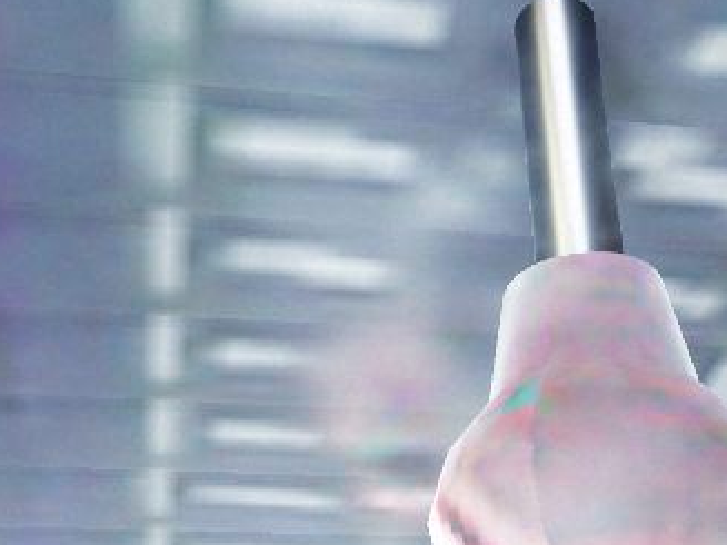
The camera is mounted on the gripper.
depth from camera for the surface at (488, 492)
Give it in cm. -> Approximately 10 cm.
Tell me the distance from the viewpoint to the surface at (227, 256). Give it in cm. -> Approximately 17 cm.
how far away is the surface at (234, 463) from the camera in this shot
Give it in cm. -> Approximately 21 cm.
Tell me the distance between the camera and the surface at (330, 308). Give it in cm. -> Approximately 18 cm.
